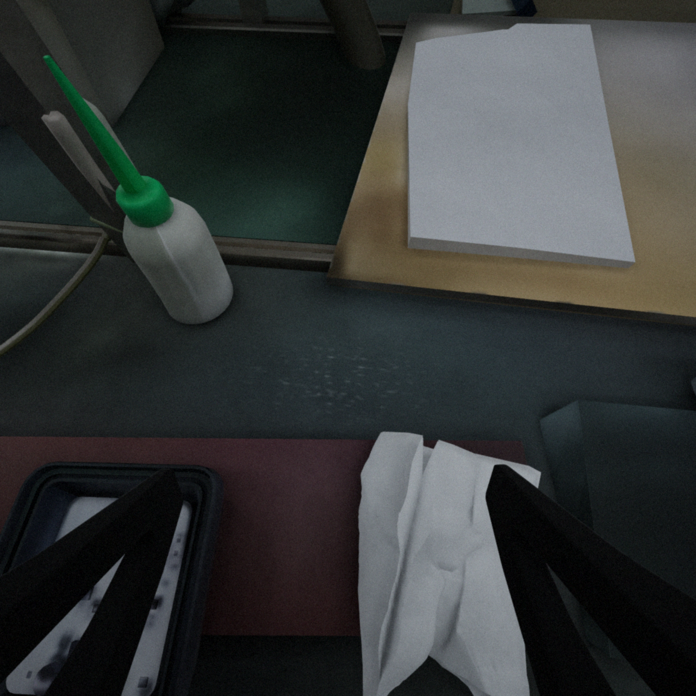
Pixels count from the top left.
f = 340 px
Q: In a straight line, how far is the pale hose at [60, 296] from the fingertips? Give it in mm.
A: 306
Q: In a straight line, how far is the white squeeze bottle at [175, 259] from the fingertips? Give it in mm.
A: 200
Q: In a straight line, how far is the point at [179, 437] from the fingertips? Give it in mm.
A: 202
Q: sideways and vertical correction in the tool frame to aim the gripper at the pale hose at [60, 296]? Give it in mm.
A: 232 left and 19 down
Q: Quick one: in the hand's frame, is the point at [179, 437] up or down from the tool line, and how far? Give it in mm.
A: 103 down
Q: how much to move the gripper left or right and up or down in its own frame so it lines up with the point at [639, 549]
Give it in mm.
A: 180 right and 125 down
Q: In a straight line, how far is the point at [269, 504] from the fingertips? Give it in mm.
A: 140
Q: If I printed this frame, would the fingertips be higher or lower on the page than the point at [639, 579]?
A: higher
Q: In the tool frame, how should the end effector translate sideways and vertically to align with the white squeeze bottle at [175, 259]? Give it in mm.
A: 112 left and 20 up
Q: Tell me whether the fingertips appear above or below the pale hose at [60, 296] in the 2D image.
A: below
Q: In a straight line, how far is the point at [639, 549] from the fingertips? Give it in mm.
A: 226
